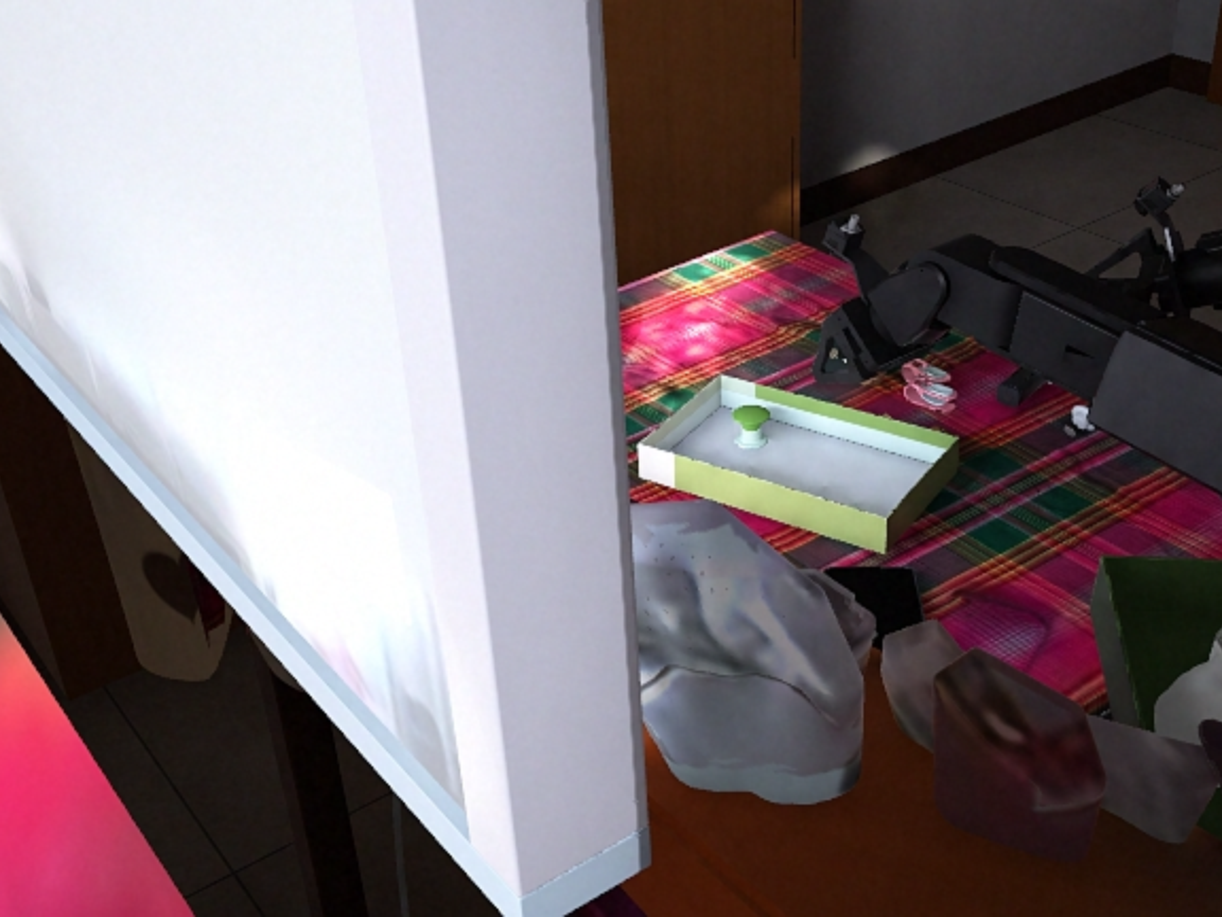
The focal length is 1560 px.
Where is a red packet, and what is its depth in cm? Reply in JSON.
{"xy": [1000, 737], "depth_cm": 69.7}
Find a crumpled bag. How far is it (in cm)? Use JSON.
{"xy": [730, 659], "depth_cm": 74.4}
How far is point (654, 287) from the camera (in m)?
1.80
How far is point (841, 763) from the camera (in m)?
0.76
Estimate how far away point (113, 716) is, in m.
2.40
